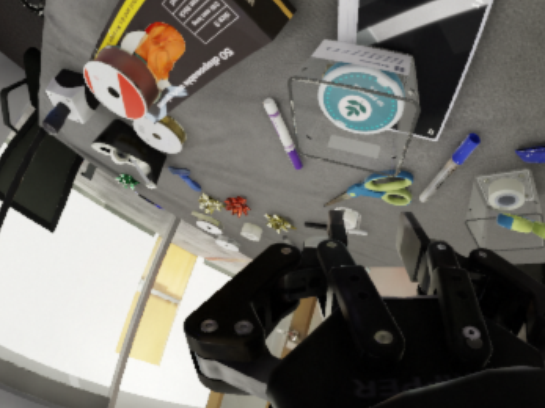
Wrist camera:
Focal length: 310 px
| the black box seen at column 214, row 21 sideways distance from gripper | 11.5 cm to the left |
| remaining stroke from the jaw tips to the black box seen at column 214, row 21 | 10.5 cm |
| left or right from the gripper to the clear plastic box seen at column 369, row 71 | right |
| remaining stroke from the jaw tips to the red white ribbon spool seen at column 132, row 76 | 14.1 cm |
| the clear plastic box seen at column 369, row 71 forward distance from tips along the gripper's axis | 9.1 cm |
